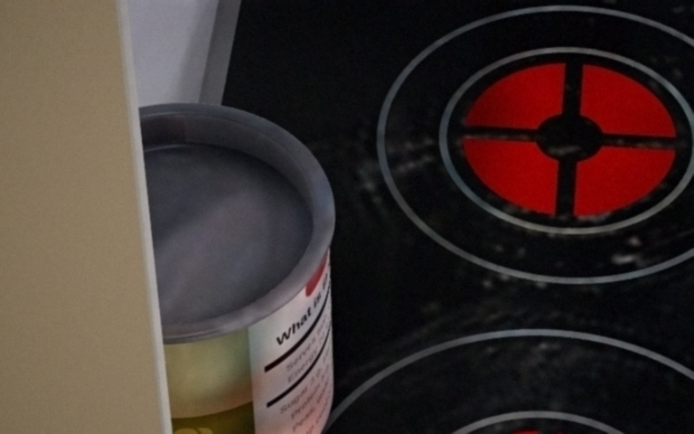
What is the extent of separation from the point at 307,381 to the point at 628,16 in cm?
15.6

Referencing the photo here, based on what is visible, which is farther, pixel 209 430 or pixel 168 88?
pixel 168 88

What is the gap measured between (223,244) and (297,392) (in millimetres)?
35

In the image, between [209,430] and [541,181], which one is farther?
[541,181]

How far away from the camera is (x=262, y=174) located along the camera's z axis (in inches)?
23.19

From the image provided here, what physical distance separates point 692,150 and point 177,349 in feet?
0.529

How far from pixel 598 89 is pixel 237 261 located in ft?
0.444

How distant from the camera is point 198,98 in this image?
674 millimetres

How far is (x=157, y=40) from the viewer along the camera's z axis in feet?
2.285

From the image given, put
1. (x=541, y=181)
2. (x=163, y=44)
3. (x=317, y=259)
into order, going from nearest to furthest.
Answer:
(x=317, y=259) < (x=541, y=181) < (x=163, y=44)

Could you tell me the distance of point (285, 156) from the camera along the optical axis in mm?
584

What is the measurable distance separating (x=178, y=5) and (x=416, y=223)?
0.328 feet

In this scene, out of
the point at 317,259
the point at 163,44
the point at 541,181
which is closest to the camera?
the point at 317,259

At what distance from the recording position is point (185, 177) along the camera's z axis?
589mm

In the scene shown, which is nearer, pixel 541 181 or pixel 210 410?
pixel 210 410

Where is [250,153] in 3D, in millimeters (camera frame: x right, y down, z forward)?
(-20, -13, 592)

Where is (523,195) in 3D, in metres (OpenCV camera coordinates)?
(0.041, -0.005, 0.649)

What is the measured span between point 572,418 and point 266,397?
73 mm

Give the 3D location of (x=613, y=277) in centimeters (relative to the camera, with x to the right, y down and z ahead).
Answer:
(6.0, 1.4, 63.2)

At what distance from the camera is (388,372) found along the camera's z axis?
0.614 m

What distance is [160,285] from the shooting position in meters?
0.569

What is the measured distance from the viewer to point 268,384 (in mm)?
570

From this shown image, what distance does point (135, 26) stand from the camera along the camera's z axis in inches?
27.55
